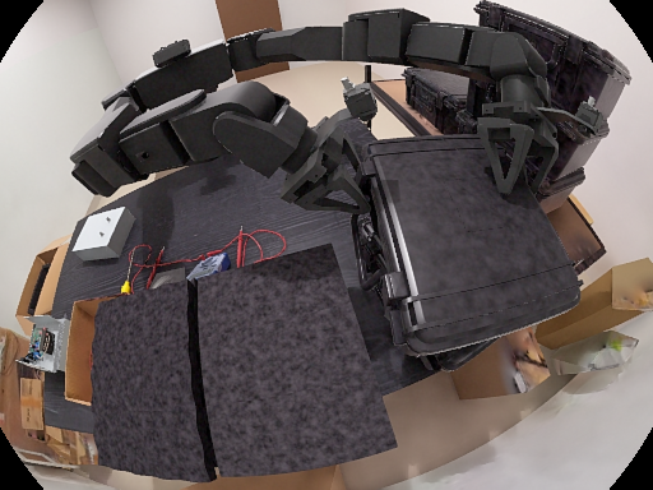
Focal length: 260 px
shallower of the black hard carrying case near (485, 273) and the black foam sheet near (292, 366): The black hard carrying case
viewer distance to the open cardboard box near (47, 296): 52.2 centimetres
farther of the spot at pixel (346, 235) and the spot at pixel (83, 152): The spot at pixel (346, 235)
